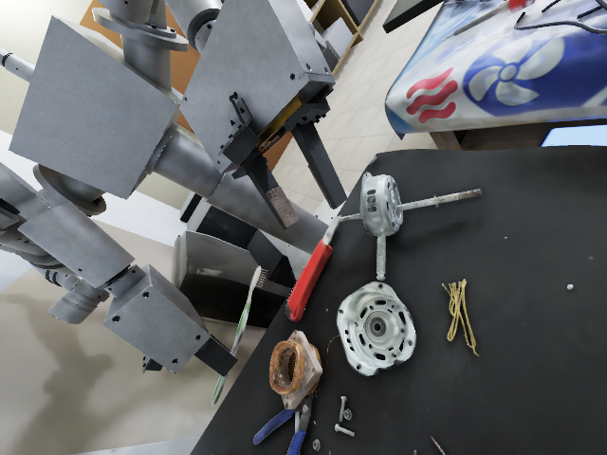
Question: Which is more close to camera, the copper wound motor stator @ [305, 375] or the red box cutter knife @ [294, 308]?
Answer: the copper wound motor stator

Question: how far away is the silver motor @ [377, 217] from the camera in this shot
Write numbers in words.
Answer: ten inches

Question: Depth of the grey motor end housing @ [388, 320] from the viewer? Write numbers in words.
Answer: nine inches

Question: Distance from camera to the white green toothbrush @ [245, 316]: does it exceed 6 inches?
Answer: yes

